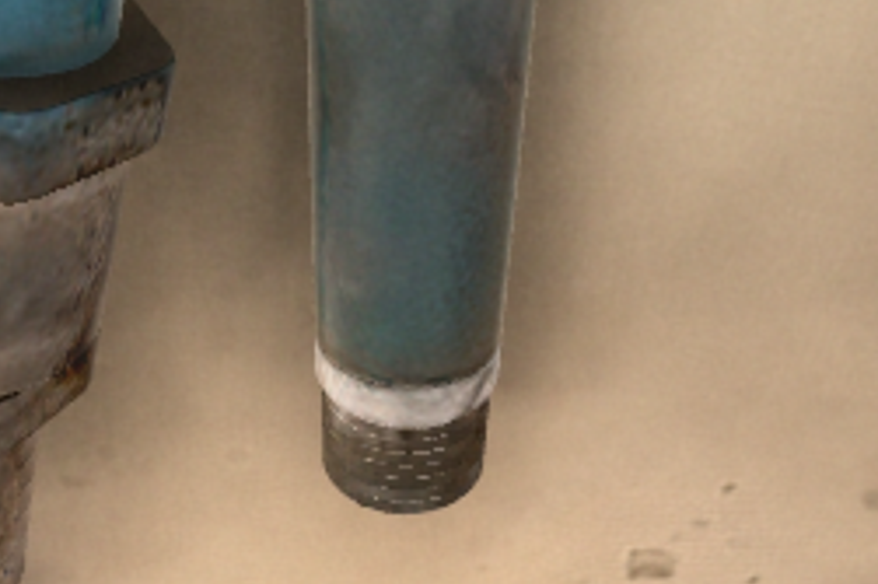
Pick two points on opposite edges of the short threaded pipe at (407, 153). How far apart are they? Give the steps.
Actual span ≈ 2.0 cm
Edges: (311, 153), (520, 153)
Span in pixels = 520 - 311 = 209 px
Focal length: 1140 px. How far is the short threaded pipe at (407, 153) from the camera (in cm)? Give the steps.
Distance from the camera = focal length · actual span / span in pixels = 1140 · 2.0 / 209 = 10.9 cm
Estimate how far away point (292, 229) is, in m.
0.133
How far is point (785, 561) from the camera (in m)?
0.168
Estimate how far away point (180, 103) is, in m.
0.123
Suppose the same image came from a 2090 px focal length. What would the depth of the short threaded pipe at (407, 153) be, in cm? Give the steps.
Distance from the camera = focal length · actual span / span in pixels = 2090 · 2.0 / 209 = 20.0 cm
